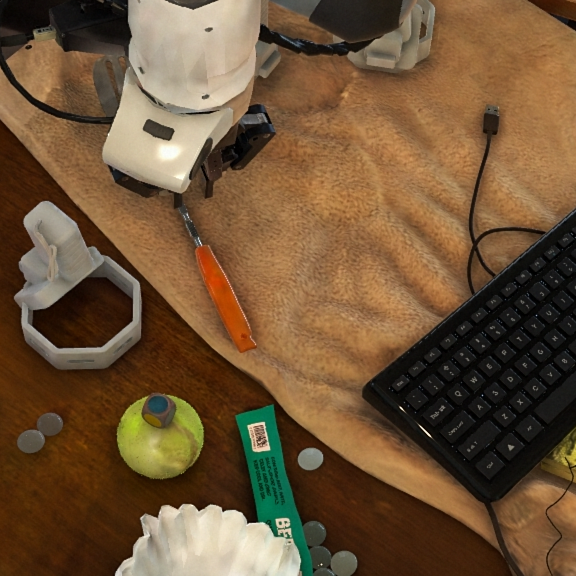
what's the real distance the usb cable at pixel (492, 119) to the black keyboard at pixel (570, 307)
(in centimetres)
Just about 21 cm.
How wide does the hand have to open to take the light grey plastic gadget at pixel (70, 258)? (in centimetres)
My estimate is 11 cm.
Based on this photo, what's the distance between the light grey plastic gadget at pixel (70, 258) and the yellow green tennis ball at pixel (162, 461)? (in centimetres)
About 17 cm, straight-line.
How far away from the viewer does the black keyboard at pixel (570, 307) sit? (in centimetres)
Around 124 cm.
